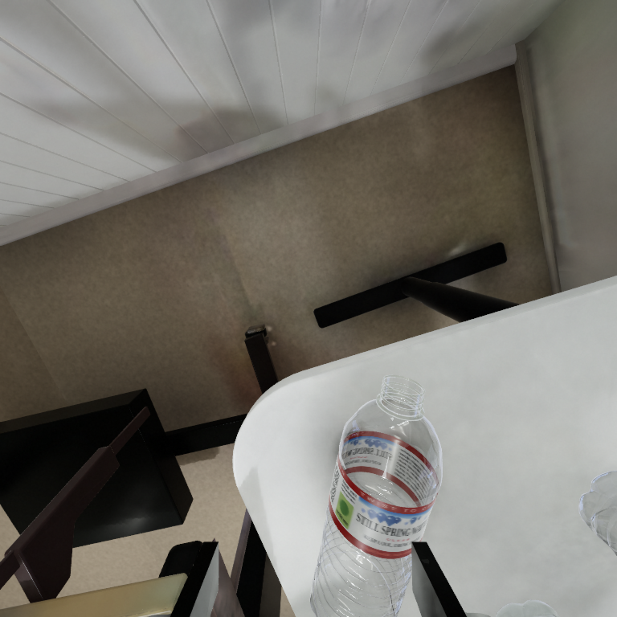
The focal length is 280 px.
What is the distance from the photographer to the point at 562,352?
0.204 meters

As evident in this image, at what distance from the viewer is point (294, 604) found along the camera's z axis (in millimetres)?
254

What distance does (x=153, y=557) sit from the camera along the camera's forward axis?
1.182 metres

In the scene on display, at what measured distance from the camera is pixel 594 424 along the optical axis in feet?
0.711

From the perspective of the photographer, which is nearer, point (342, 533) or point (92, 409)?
point (342, 533)

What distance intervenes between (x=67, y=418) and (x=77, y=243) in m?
0.538

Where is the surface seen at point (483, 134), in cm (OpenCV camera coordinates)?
(53.1, -52.9, 84.7)

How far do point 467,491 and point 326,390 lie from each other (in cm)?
14.8

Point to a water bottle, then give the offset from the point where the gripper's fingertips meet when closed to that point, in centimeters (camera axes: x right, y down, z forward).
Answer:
(369,549), offset (3.2, 2.7, 2.8)

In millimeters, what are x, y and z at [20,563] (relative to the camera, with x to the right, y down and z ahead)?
(-267, 236, 258)

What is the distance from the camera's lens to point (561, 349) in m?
0.203

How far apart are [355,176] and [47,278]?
41.92 inches

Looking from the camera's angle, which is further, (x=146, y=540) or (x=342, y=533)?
(x=146, y=540)

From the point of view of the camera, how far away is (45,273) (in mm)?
926

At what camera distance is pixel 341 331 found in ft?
3.203

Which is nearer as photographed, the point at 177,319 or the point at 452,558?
the point at 452,558

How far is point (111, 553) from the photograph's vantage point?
1.176 meters

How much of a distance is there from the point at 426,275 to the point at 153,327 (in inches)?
37.07
